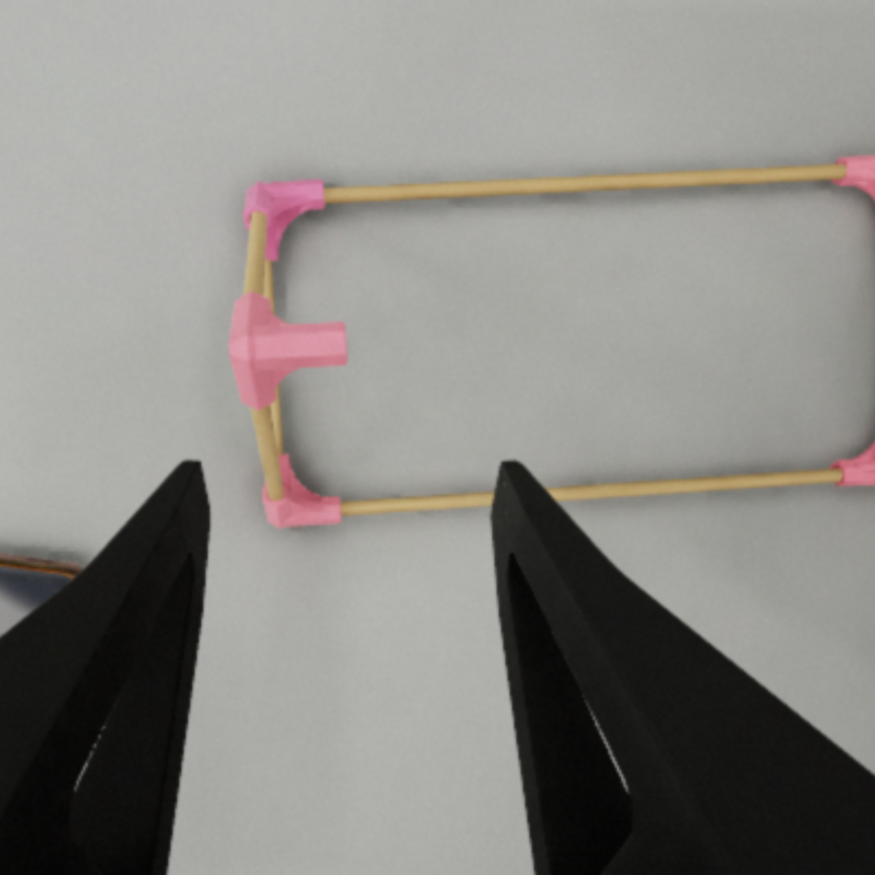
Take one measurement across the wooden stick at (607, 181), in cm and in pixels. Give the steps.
True span: about 17.1 cm
Endpoints: (323, 195), (846, 171)
Apparent span = sqrt((846 - 323)^2 + (195 - 171)^2) = 524 px
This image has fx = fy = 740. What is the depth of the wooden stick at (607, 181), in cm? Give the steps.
Depth = focal length * true span / apparent span = 740 * 17.1 / 524 = 24.1 cm
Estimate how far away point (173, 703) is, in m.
0.108
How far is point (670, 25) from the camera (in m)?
0.242
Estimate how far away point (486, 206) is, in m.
0.245
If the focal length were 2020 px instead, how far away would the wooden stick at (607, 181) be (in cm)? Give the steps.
Depth = focal length * true span / apparent span = 2020 * 17.1 / 524 = 65.9 cm
